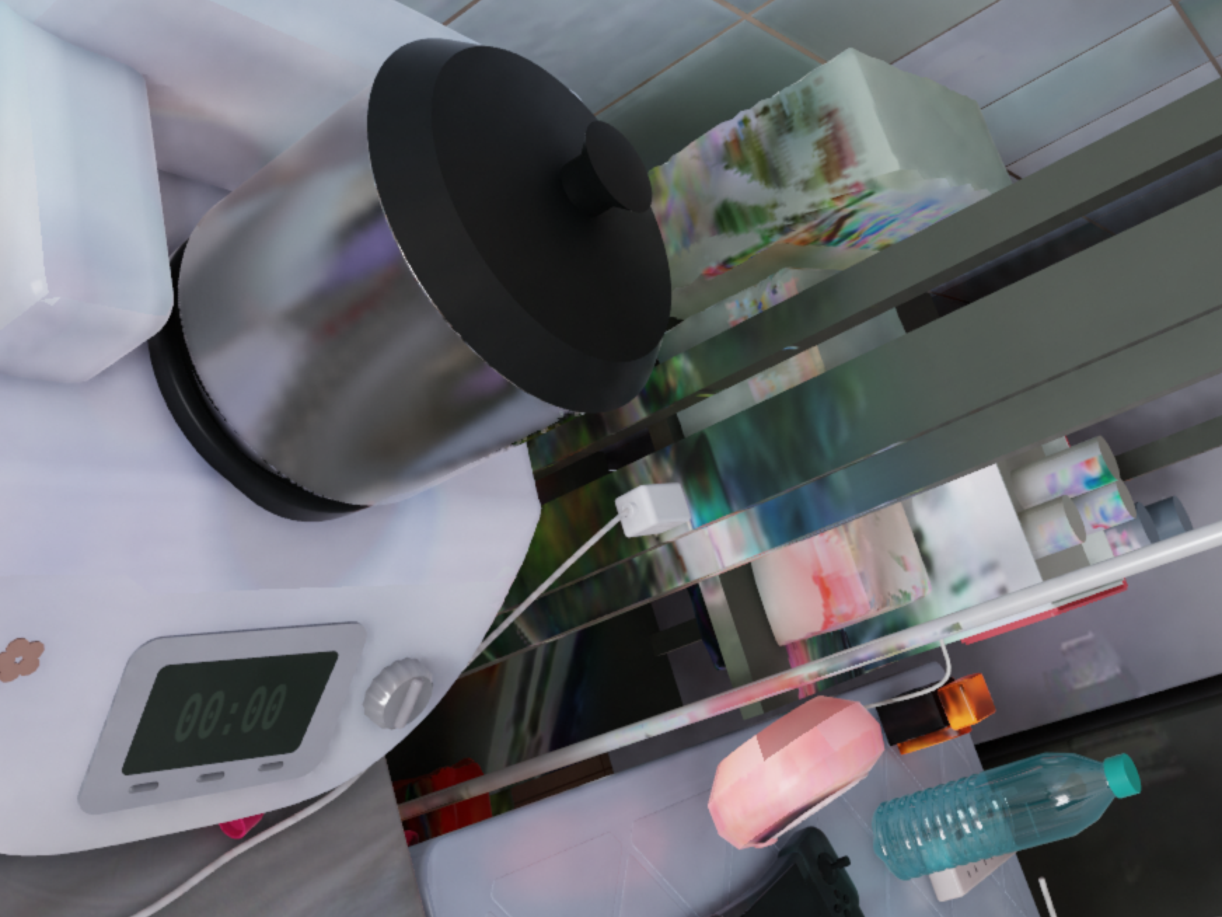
real length of the water bottle seen at (992, 809) (centimetres)	23.6
farther item, the water bottle seen at (992, 809) vs the container	water bottle
longest side of the container (centimetres)	15.3
